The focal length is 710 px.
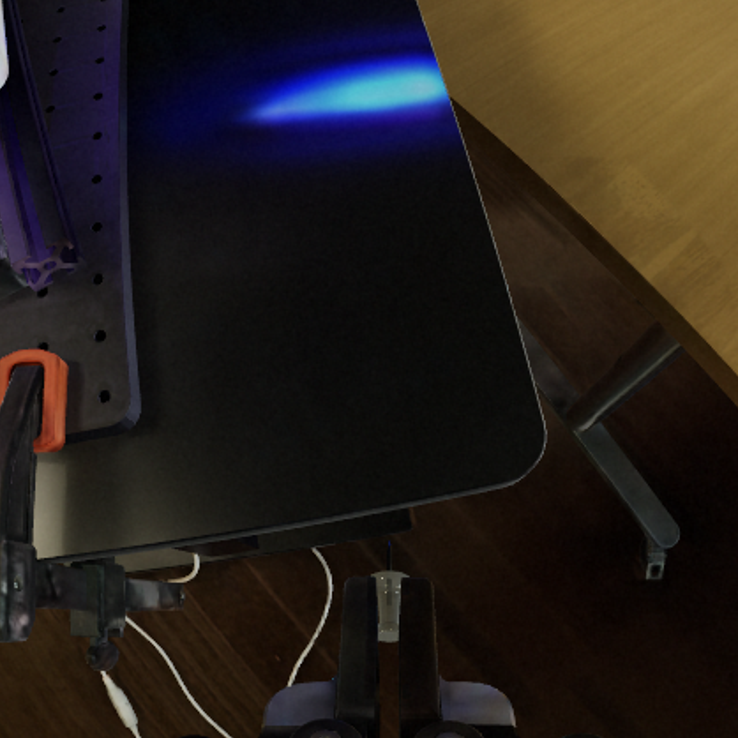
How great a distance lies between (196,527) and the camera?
25.3 cm

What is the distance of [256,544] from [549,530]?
1.662ft

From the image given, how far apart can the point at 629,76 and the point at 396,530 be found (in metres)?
0.78

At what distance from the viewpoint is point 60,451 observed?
262 mm

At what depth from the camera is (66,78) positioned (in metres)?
0.31

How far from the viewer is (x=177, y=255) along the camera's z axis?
0.951 ft

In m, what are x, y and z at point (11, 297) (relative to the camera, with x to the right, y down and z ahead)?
(-0.150, -0.030, 0.270)

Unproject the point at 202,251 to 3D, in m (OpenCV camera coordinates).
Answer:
(-0.071, -0.050, 0.290)

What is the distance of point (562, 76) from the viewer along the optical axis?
1.904 feet

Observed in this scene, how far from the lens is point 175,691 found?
109.7 cm

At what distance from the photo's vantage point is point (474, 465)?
0.855 feet

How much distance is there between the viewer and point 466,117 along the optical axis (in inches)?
22.49

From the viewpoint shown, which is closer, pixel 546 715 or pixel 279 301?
pixel 279 301

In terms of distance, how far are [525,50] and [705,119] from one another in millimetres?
179

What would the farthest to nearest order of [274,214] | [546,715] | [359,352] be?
[546,715] → [274,214] → [359,352]

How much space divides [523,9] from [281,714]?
2.177ft

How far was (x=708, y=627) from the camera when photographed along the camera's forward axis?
1128mm

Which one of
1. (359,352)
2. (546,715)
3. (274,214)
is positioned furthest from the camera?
(546,715)

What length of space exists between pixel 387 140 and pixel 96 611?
0.25m

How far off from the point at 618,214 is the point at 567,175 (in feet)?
0.17

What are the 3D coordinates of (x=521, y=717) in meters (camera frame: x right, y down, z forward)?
(0.258, 0.597, 1.085)
